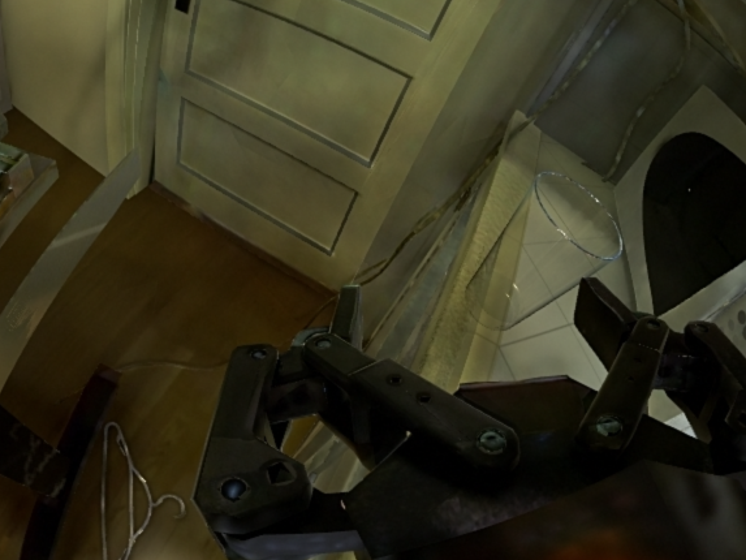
Q: how far forward along the gripper's pointing direction is the surface at 482,334 relative to the finger tips
A: 15.2 cm
Q: What lateral offset do the fingertips have to make up to be aligned with the tall clear glass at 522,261?
A: 6.3 cm to the right
Q: Measure the sideways offset of the surface at 482,334 from the jaws.
A: 4.6 cm to the right
Q: How far away from the viewer does the tall clear glass sit?
A: 29.8 cm
